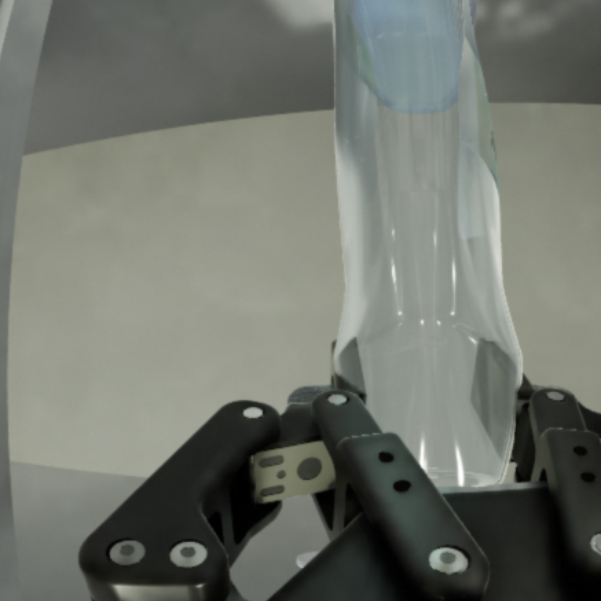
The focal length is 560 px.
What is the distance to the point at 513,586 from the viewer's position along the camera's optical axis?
2.78 inches

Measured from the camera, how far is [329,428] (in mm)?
112

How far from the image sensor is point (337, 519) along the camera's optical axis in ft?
0.347

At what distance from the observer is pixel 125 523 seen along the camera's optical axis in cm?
8.2

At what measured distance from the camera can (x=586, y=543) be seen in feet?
0.228

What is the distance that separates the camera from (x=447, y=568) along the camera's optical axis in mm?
67

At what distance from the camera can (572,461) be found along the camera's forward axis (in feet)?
0.296

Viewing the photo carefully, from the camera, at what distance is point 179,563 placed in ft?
0.242

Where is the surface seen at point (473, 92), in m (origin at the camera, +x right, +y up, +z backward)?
(0.039, 0.047, -0.116)

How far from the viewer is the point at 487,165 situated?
121 mm
